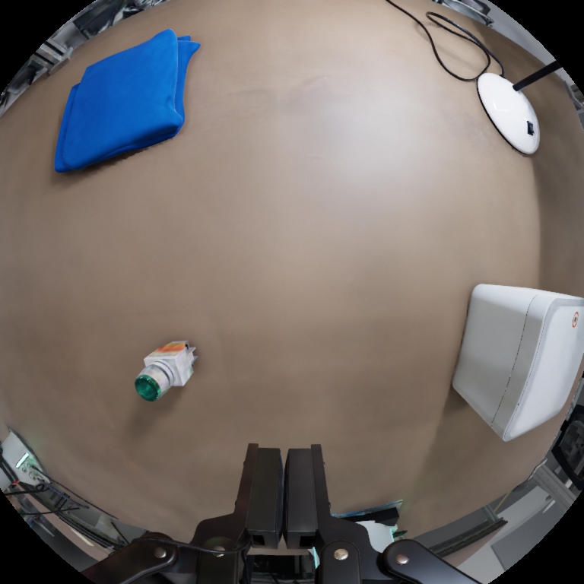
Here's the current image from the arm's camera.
distance camera the spot at pixel (120, 136)
Give it in centimeters. Number only.
Answer: 17.7
Camera distance of the white desk lamp located at (512, 129)? Give it in centimeters. Number only.
Answer: 17.6
Can you tell me whether the blue folded cloth located at (128, 108) or the white box located at (544, 342) is closer to the camera?
Answer: white box
What is the depth value of the spot at pixel (178, 265)? Give it in centimeters. Number only.
Answer: 22.8
Am I right that the spot at pixel (398, 445) is closer to the camera than the spot at pixel (156, 153), or not? Answer yes or no.
Answer: no
What's the depth of the spot at pixel (232, 519) in this frame? Give it in centimeters. Number only.
Answer: 5.6
